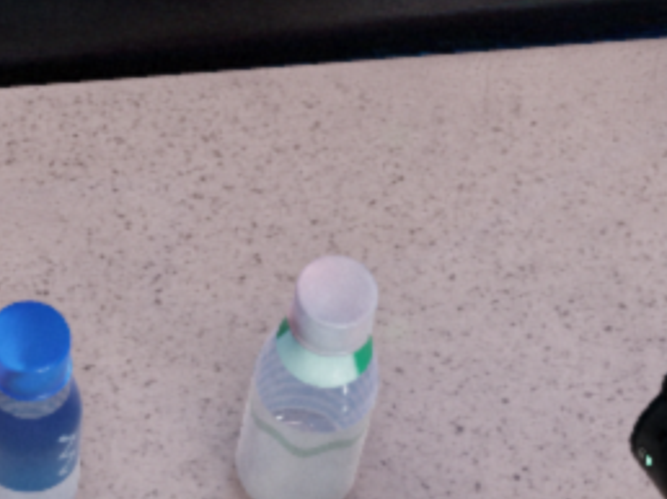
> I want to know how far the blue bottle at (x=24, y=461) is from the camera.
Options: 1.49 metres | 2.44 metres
1.49 metres
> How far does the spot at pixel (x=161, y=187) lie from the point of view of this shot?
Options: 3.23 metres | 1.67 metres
1.67 metres
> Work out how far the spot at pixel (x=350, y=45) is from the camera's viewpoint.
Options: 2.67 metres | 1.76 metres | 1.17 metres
1.76 metres
